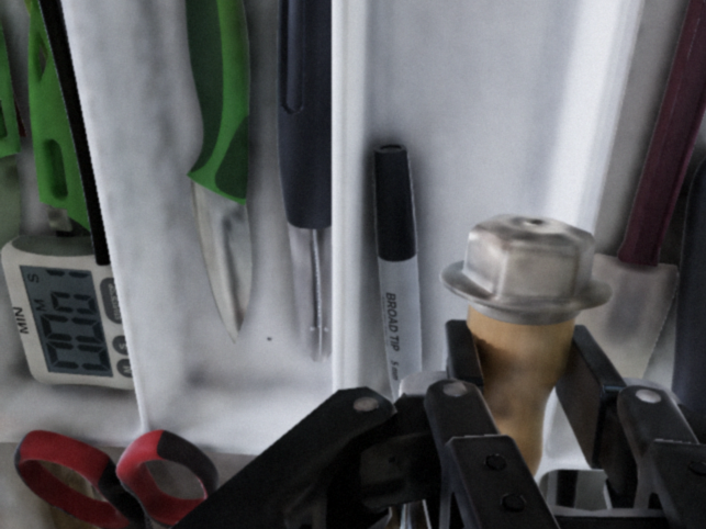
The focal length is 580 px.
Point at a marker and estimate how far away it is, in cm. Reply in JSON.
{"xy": [404, 308], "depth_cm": 27.4}
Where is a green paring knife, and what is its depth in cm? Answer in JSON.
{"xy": [222, 179], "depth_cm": 25.5}
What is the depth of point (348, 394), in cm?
11.7
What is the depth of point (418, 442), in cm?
11.2
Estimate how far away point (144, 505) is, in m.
0.29
